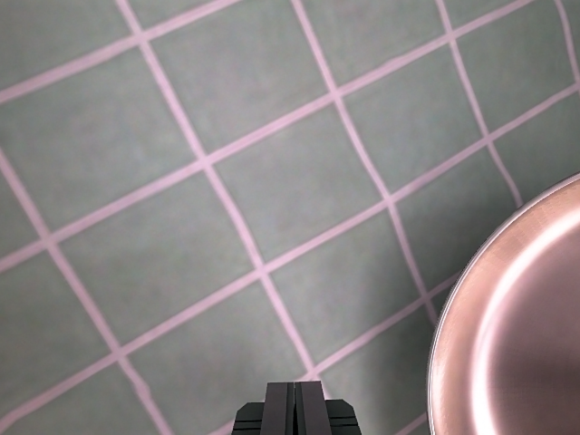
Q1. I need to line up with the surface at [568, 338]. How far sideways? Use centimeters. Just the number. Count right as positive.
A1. 8.1

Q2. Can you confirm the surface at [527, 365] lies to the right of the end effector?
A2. Yes.

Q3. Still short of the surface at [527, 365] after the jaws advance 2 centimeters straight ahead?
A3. Yes.

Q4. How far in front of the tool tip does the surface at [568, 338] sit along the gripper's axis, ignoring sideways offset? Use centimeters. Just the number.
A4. 2.9

